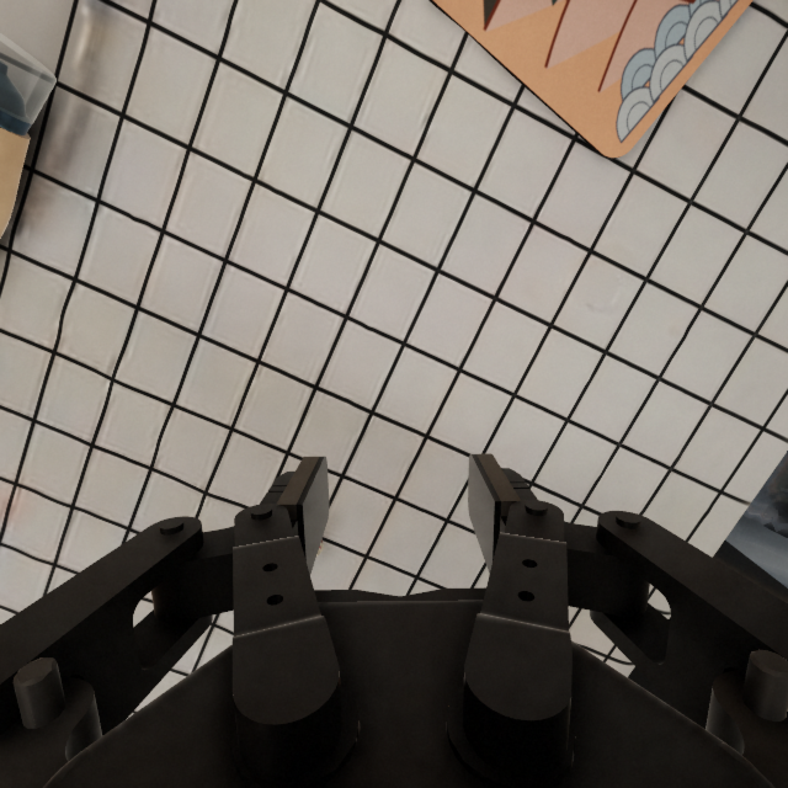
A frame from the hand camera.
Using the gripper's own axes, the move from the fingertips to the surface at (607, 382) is thirteen centimetres right, zero centimetres up and fifteen centimetres forward.
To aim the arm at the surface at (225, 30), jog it nine centimetres left and nineteen centimetres up.
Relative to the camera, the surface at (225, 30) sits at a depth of twenty-four centimetres.
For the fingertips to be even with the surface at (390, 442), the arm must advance fifteen centimetres.
